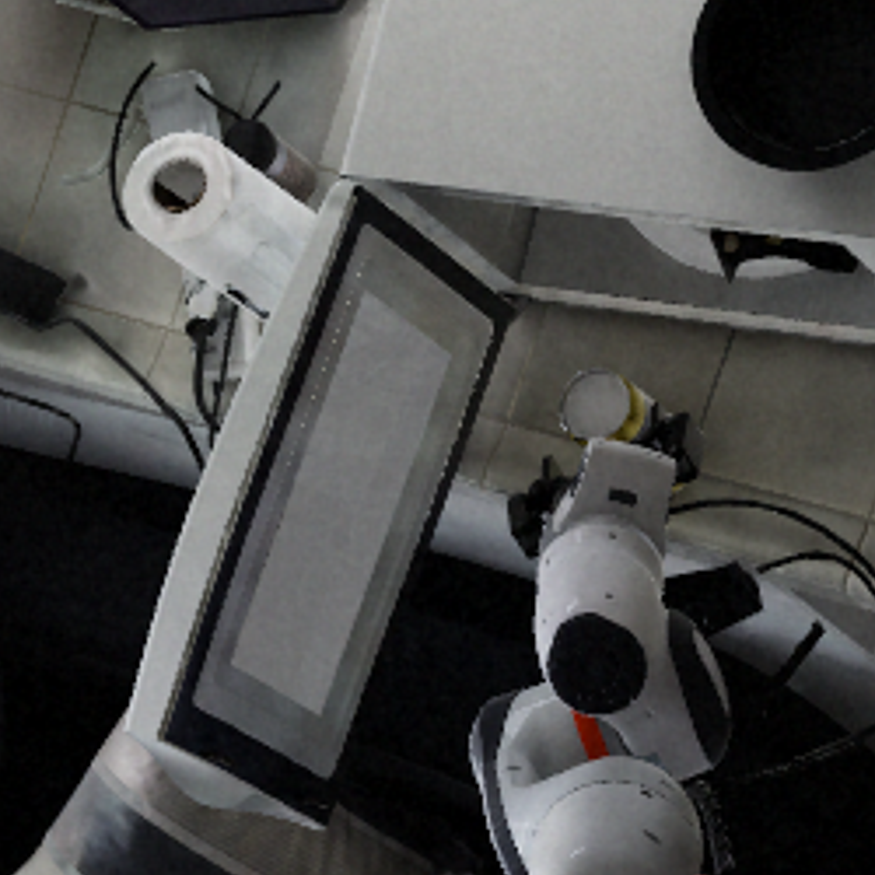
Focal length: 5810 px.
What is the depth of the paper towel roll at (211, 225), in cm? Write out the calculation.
Actual size ≈ 8.8 cm
Opposite edges: (183, 265), (253, 168)
Size in pixels = √((253 − 183)² + (265 − 168)²) = 120 px
Depth = focal length × actual size / size in pixels = 5810 × 8.8 / 120 = 426.1 cm
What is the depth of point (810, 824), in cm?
478.3
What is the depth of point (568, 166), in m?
4.091
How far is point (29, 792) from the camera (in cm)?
500.8
